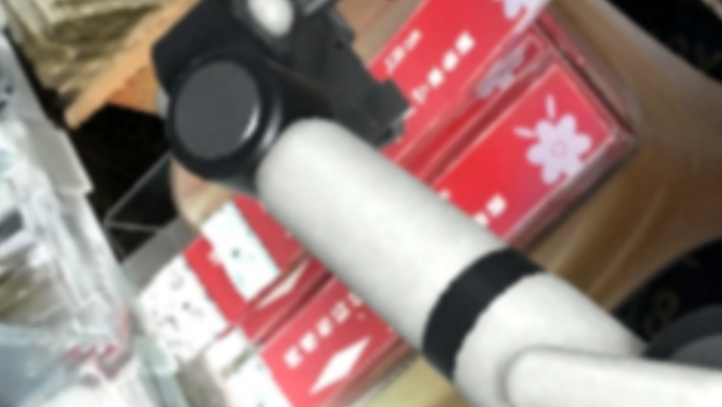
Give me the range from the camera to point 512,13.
approximately 1.20 metres

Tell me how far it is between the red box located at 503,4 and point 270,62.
approximately 0.27 metres

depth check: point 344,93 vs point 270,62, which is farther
point 344,93

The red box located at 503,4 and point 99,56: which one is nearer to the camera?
the red box located at 503,4

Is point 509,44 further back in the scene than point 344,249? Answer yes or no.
yes

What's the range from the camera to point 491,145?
approximately 1.23 metres

